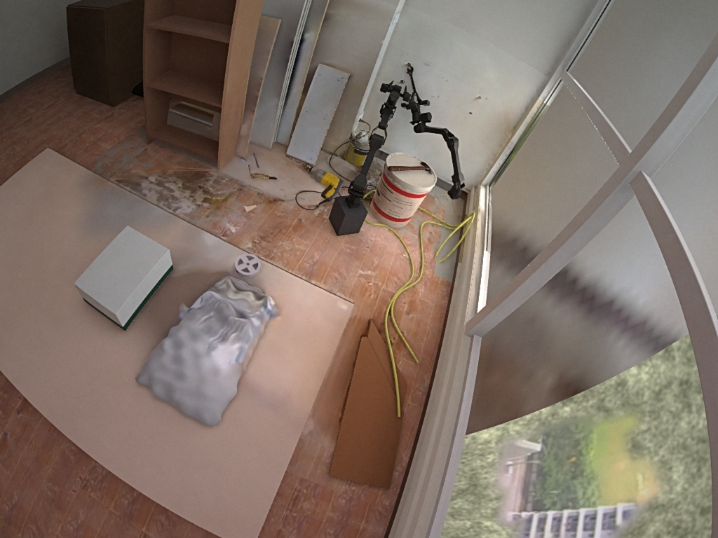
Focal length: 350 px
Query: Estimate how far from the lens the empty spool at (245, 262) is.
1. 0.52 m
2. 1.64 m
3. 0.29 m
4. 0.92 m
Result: 2
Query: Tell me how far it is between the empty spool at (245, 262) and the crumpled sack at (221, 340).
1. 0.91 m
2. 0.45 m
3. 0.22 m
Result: 2
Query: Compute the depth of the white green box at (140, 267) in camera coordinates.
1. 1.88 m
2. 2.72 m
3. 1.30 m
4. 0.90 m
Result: 3
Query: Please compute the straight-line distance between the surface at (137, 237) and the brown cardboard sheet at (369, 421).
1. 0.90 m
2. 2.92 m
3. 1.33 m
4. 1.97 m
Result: 3
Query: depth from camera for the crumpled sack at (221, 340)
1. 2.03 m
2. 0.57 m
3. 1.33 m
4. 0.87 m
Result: 3
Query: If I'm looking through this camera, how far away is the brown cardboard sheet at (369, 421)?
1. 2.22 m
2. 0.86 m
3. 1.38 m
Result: 3
